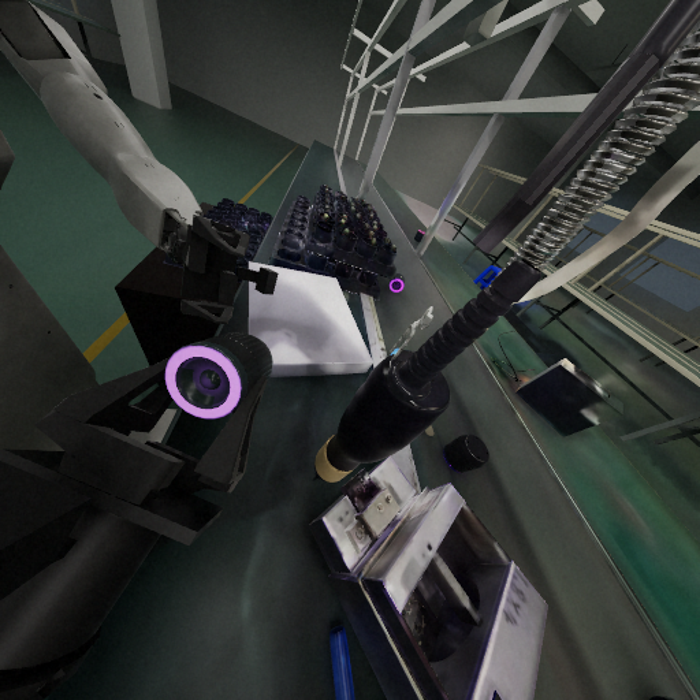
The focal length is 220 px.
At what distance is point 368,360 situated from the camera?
1.601 feet

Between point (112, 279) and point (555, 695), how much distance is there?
7.467 ft

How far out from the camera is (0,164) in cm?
18.3

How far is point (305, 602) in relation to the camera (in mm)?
247

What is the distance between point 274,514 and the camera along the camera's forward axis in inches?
11.31

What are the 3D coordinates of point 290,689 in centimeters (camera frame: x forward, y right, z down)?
(20.7, -5.7, 32.5)

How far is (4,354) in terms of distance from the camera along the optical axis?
0.258 m

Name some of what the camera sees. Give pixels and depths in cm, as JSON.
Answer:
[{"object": "silver screw feeder", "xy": [486, 600], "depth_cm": 20.0}, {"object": "black round loudspeaker", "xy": [226, 372], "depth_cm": 15.0}, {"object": "black electric screwdriver", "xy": [394, 417], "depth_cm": 10.4}]

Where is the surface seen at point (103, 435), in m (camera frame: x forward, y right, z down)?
(0.119, -0.135, 0.047)

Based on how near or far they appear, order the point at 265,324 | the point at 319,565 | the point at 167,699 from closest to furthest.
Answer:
the point at 167,699, the point at 319,565, the point at 265,324

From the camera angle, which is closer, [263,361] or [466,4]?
[263,361]

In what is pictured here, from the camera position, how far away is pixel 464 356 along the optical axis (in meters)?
0.738

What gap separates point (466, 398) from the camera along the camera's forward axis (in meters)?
0.594

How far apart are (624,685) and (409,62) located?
1632 millimetres

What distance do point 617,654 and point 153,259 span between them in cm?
144.2

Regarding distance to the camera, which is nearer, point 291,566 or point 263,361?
point 263,361

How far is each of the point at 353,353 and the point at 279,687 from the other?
426 millimetres

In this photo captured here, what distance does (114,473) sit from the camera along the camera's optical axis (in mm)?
115
